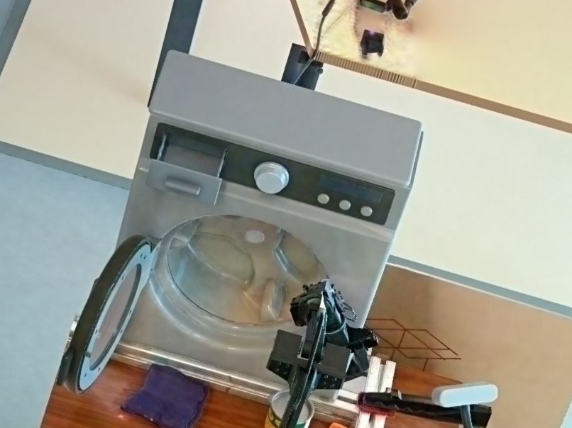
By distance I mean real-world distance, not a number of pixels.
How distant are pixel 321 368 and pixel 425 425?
0.629 m

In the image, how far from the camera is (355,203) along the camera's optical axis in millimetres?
4248

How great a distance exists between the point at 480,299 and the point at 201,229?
0.451m

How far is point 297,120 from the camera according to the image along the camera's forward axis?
4.251 metres

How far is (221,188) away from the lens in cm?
426.2

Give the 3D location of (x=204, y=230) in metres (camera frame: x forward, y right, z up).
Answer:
(4.466, -0.122, -0.025)

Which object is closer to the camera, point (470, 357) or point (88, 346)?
point (88, 346)

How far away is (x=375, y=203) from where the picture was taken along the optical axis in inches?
166.96

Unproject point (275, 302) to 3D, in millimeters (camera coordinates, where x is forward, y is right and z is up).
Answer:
(4476, -17, -134)

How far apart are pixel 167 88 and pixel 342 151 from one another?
0.266 metres

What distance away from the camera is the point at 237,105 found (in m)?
4.246

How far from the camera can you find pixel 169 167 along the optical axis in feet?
13.686

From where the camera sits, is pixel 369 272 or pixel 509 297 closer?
pixel 369 272

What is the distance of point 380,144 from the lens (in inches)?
167.48

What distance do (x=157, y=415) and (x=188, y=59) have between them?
0.543 m

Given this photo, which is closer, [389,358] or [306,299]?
[306,299]

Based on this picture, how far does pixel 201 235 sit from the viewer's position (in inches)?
176.97
